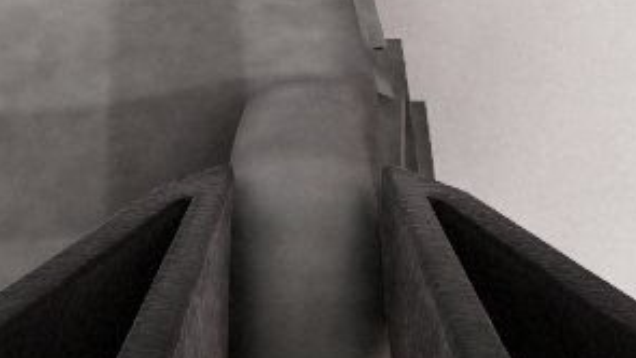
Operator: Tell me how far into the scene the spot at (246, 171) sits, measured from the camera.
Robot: 70 mm.
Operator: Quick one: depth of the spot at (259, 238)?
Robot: 66 mm.
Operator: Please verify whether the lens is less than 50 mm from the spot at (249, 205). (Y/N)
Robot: N.
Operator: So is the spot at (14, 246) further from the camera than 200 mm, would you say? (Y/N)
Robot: N.
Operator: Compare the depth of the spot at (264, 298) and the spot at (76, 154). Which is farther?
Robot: The spot at (76, 154).
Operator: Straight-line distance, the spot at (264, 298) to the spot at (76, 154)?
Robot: 37 mm.
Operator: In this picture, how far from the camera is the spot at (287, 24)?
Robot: 97 mm.
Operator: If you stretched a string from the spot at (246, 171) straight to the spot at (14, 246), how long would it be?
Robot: 33 mm.
